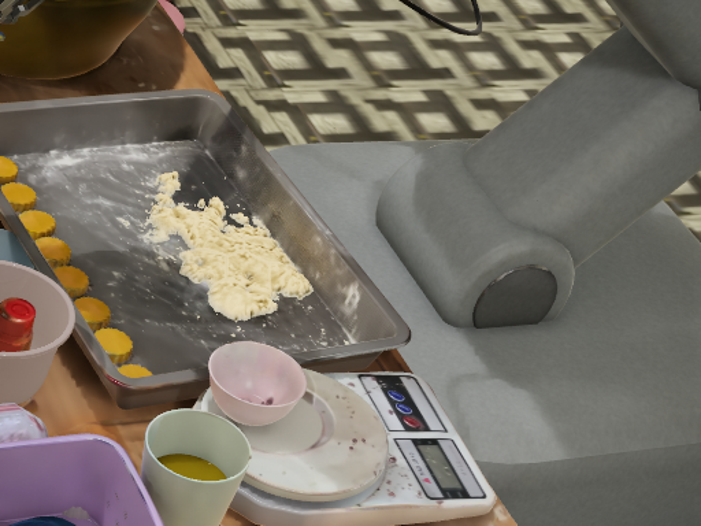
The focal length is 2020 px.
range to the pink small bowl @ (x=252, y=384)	1.73 m
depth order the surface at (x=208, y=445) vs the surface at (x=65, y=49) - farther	The surface at (x=65, y=49)
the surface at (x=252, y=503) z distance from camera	1.65 m
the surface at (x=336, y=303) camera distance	1.92 m
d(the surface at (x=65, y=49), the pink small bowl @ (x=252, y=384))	0.52 m
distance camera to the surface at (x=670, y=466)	2.09 m
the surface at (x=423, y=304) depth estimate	2.12 m
